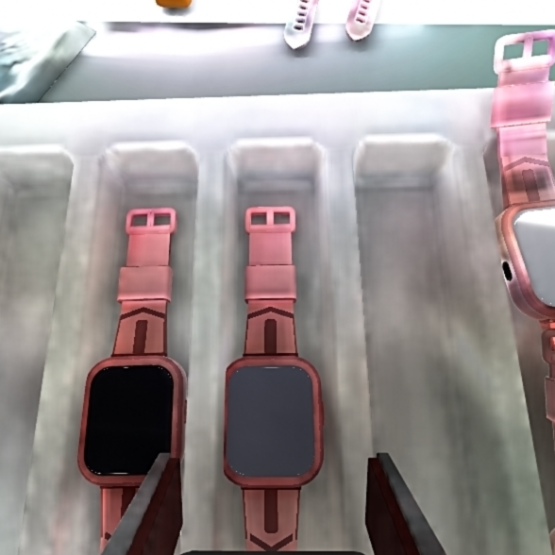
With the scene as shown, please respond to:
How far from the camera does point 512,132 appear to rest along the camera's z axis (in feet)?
0.593

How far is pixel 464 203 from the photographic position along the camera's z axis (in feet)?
0.577

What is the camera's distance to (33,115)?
195 mm

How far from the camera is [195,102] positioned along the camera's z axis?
194 mm

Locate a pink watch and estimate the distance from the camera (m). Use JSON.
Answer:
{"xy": [273, 410], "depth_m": 0.160}

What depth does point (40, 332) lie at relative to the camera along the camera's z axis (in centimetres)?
18.6

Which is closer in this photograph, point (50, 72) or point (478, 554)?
point (478, 554)

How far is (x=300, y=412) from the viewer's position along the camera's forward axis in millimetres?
159

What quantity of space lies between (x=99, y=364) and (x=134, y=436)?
3.5 cm

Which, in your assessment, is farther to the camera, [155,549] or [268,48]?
[268,48]

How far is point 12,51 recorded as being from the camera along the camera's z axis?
10.64 inches

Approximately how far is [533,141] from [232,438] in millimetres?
191

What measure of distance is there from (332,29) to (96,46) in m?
0.176

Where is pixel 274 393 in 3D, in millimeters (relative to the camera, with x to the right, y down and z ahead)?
(-1, 49, 161)

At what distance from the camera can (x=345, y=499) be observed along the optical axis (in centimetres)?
14.2

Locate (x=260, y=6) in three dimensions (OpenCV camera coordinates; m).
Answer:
(-0.013, -0.202, 0.291)

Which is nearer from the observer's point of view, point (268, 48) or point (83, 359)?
point (83, 359)

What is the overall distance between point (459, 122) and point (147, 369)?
18.5cm
